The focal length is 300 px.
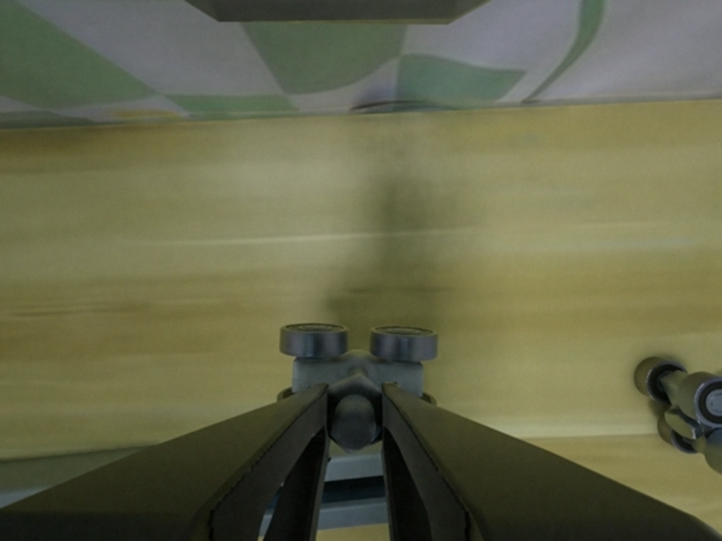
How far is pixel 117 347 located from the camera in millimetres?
249

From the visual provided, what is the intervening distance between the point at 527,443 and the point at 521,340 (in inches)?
9.46

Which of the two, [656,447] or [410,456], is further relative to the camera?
[656,447]

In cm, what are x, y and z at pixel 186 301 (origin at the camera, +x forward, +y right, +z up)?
(24.8, -14.6, -2.6)

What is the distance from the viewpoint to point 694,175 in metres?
0.245

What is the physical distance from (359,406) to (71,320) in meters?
0.298

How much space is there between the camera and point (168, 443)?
3.9 centimetres

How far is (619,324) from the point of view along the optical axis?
0.816 ft

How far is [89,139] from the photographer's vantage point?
0.804ft

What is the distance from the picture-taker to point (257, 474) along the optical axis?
0.035 meters

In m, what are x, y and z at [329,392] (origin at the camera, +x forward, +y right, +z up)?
(0.086, -0.009, -0.035)

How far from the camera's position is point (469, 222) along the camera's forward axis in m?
0.247

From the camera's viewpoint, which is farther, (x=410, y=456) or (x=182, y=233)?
(x=182, y=233)

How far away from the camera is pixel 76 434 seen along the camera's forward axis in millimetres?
251

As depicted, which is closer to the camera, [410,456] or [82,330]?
[410,456]

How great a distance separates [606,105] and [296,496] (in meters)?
0.336

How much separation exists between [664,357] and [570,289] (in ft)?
0.321
